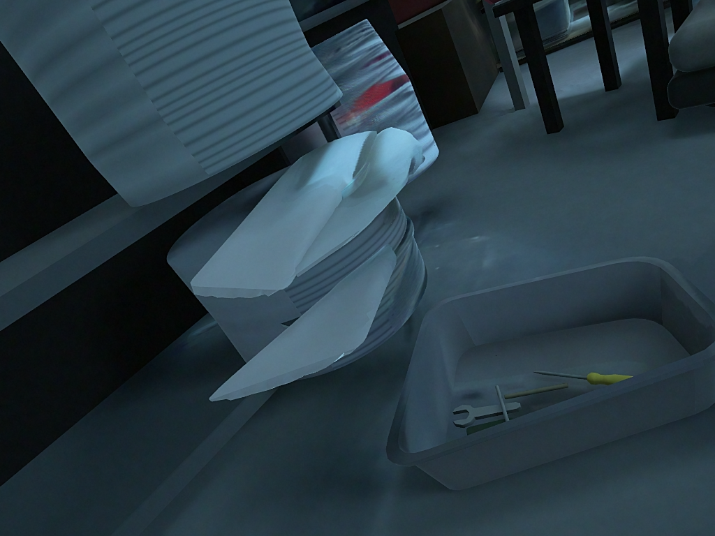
### Say the depth of pixel <258, 68>. Report lengths in cm. Answer in JSON.
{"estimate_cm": 57.2}

### Estimate the camera's range to the low stool at <528, 43>. Report lengths in cm. Answer in JSON.
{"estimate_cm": 120.1}

### How far back from the lens is pixel <234, 222>? Report lengths in cm. Answer in JSON.
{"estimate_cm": 73.5}

### distance from pixel <456, 99> to pixel <101, 100>? Report lengths in cm. Answer in JSON.
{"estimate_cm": 150.5}

